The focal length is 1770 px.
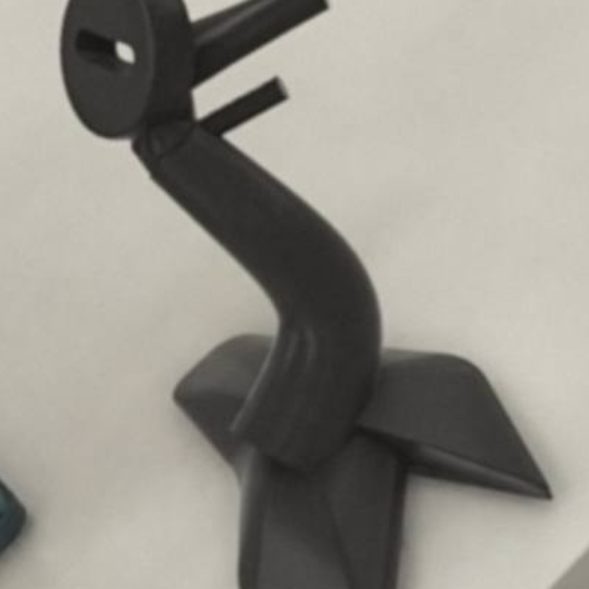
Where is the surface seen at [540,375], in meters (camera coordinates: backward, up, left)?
(-0.617, -0.028, -0.086)

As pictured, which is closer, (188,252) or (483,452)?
(483,452)

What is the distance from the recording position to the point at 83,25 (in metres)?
0.590

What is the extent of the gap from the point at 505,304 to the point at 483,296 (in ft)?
0.037

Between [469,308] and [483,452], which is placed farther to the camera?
[469,308]

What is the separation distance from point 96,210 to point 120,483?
17.4 centimetres

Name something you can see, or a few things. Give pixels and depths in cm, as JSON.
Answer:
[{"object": "black scanner stand", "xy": [315, 400], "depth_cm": 59.4}]

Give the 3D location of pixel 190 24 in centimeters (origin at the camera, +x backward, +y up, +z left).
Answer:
(-57.1, 8.6, 3.3)

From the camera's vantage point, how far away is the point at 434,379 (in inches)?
24.20

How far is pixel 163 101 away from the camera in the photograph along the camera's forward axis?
57.0 centimetres

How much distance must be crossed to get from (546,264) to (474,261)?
0.031 m

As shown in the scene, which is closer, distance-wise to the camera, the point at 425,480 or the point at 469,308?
the point at 425,480

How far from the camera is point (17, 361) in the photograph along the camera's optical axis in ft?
2.518

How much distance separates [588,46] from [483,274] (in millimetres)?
120

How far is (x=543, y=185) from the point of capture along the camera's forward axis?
681 mm

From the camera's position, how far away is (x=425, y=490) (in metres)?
0.606

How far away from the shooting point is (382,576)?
574mm

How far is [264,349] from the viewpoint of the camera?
2.186 feet
